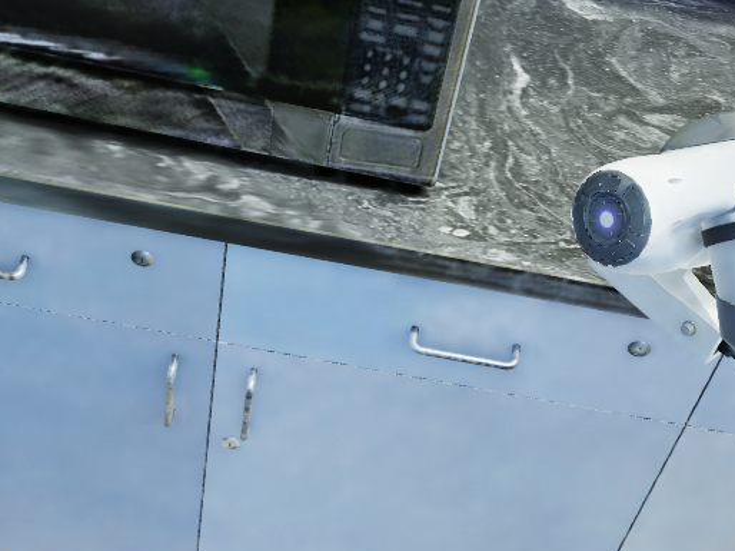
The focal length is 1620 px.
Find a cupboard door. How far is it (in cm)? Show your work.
Pixel: (419, 470)
Endpoints: (206, 467), (621, 541)
Size in the image = sqrt((621 - 206)^2 + (541 - 467)^2) = 422 px
Real size ≈ 48.2 cm
Distance = focal length * real size / size in the image = 1620 * 48.2 / 422 = 185.0 cm
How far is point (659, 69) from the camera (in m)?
1.655
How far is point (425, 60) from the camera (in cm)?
137.3
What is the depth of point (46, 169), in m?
1.471
